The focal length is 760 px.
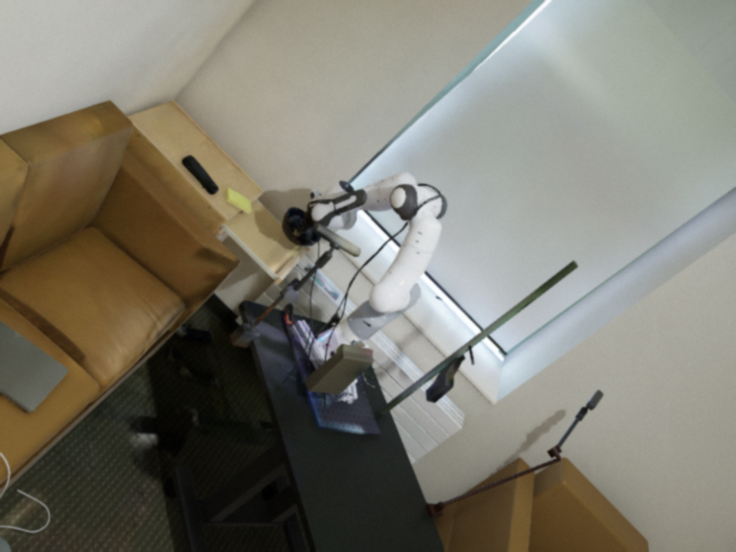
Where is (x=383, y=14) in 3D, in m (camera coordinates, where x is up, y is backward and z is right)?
(1.029, -3.008, 0.062)

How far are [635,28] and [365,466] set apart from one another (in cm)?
207.9

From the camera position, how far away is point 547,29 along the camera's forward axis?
3225 mm

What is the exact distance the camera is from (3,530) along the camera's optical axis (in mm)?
2331

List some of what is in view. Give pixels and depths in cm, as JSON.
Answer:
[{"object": "black elongated case", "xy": [195, 166], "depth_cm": 296.5}]

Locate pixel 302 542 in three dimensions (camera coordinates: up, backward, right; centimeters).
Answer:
(-105.7, -302.3, -26.0)

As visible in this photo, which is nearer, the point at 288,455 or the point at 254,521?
the point at 288,455

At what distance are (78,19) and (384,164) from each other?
1.854 m

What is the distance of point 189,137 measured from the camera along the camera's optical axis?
3.146 metres

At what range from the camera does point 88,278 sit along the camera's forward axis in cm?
260.8

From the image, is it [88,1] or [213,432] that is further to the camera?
[213,432]

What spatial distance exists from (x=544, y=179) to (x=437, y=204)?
106.6cm

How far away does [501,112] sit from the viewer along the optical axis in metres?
3.398

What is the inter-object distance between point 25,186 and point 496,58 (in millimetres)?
2027

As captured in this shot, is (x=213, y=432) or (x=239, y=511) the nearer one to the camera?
(x=239, y=511)

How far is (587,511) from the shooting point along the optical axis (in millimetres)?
3298

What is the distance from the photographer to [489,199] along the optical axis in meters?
3.559

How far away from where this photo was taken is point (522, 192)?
350.9 centimetres
